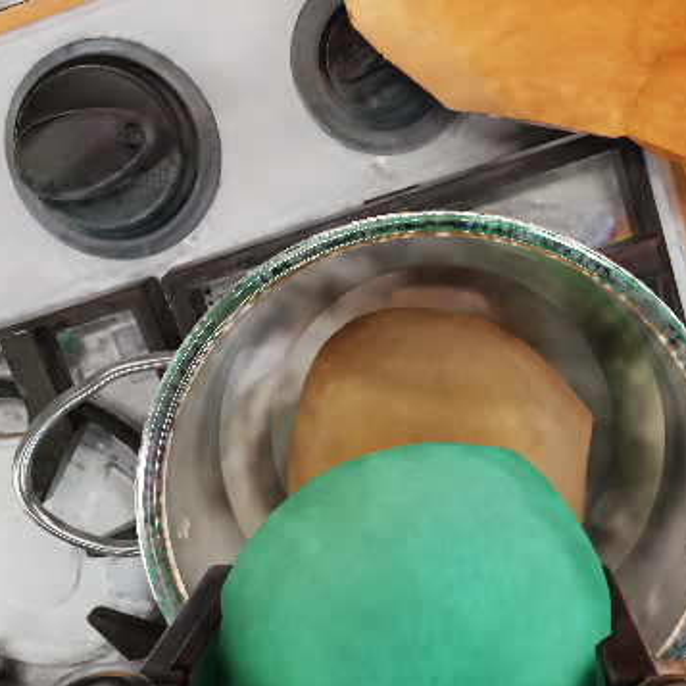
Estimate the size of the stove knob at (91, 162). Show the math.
Actual size: about 4.8 cm
Opposite edges: (44, 210), (170, 84)
Size in the image = sqrt((170 - 44)^2 + (210 - 84)^2) = 178 px
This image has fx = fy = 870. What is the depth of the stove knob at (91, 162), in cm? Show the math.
Distance = focal length * actual size / size in the image = 870 * 4.8 / 178 = 23.5 cm
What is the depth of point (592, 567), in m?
0.117
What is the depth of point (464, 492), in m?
0.117
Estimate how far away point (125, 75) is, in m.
0.226
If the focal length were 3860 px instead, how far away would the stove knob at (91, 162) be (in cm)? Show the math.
Distance = focal length * actual size / size in the image = 3860 * 4.8 / 178 = 104.1 cm
